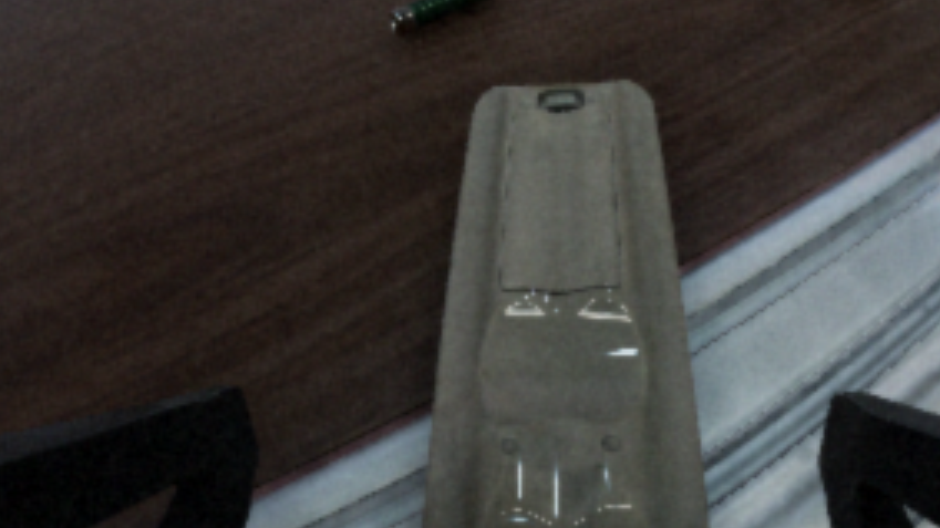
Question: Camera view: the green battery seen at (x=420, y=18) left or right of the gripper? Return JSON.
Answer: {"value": "left"}

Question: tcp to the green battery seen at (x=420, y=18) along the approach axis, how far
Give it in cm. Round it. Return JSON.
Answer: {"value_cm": 17}

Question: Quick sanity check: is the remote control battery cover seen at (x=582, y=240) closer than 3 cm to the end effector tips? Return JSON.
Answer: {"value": false}

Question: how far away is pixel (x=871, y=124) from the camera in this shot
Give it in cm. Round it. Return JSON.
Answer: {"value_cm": 20}

